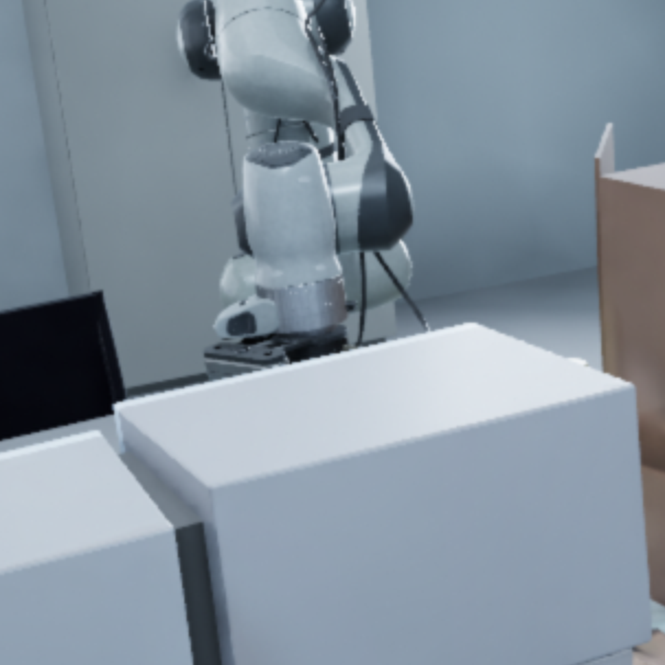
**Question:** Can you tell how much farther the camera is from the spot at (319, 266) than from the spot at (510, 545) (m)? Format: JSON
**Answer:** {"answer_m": 0.34}

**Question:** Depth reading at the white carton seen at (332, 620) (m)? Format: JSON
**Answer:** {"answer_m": 1.10}

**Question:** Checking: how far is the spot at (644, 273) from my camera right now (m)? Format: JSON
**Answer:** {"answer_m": 1.64}

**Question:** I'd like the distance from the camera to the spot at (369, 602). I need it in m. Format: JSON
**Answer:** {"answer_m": 1.11}

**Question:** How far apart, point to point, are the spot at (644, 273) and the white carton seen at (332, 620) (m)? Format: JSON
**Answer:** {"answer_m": 0.69}

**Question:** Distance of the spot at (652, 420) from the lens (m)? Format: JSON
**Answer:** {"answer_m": 1.67}

